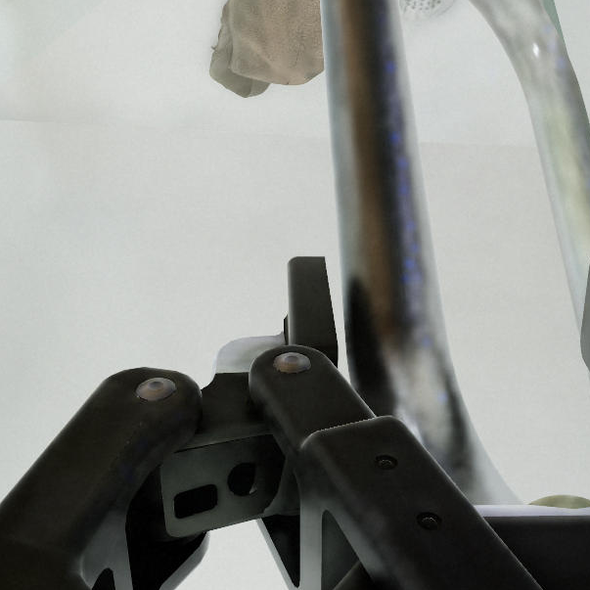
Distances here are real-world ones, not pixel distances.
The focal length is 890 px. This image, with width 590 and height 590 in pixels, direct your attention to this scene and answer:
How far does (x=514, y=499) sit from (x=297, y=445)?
0.208 ft

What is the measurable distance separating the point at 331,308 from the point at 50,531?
0.064 meters

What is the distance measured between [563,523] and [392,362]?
0.056 meters

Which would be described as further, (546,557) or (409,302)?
(409,302)

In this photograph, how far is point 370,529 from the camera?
0.088 meters

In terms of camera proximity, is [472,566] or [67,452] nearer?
[472,566]

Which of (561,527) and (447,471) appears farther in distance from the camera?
(447,471)

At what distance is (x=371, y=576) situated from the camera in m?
0.088

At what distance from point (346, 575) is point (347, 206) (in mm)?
90

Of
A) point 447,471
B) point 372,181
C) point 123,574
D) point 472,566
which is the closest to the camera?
point 472,566

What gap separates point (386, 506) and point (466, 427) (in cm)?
6.4

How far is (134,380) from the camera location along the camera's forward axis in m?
0.120

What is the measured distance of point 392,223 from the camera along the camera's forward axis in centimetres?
16.5

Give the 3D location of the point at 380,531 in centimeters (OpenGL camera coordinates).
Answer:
(0.8, -2.3, -8.7)

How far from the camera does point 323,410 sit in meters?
0.112

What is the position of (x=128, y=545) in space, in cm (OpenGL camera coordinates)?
(-2.3, -3.5, -12.4)

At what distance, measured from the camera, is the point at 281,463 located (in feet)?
0.404

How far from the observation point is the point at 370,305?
0.517 feet

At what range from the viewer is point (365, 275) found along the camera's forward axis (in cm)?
16.1

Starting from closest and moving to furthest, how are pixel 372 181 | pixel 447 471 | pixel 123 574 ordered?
pixel 123 574
pixel 447 471
pixel 372 181

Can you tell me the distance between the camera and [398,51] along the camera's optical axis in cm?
19.2

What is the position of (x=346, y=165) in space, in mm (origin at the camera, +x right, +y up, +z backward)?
(10, 25, -176)

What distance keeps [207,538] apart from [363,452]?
0.040 m
